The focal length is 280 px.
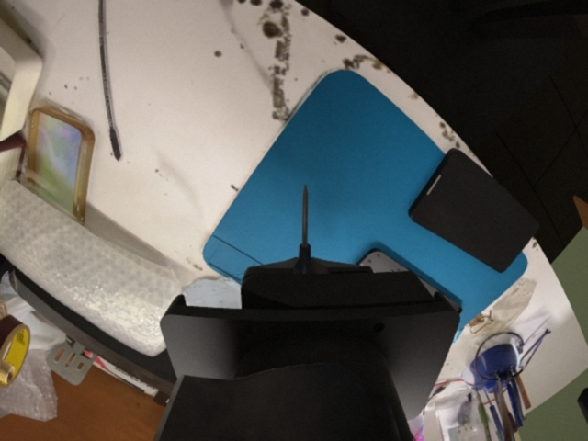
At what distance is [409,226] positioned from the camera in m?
0.23

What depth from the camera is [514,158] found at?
0.91m

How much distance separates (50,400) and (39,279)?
0.24 meters

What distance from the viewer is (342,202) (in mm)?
217

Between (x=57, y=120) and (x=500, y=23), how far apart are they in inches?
31.15

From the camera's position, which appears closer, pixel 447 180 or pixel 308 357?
pixel 308 357

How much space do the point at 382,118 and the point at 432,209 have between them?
0.08m

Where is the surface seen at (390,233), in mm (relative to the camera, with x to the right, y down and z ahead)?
(82, 11, 229)

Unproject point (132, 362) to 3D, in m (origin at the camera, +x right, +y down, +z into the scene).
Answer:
(-0.183, 0.161, 0.257)

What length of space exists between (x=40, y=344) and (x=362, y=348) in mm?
432

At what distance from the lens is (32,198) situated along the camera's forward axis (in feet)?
0.64

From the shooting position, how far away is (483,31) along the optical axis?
1.588ft

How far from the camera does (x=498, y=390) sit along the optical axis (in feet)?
0.90

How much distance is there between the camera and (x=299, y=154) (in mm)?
199

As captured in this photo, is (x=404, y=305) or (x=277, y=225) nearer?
(x=404, y=305)

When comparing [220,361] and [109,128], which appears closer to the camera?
[220,361]

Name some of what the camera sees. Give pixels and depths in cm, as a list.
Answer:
- bubble wrap roll [124, 287]: 21.3 cm
- black phone screen [443, 208]: 20.7 cm
- metal double-ended spudger [108, 111]: 18.1 cm
- small black screwdriver [302, 254]: 17.3 cm

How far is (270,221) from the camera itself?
227 millimetres
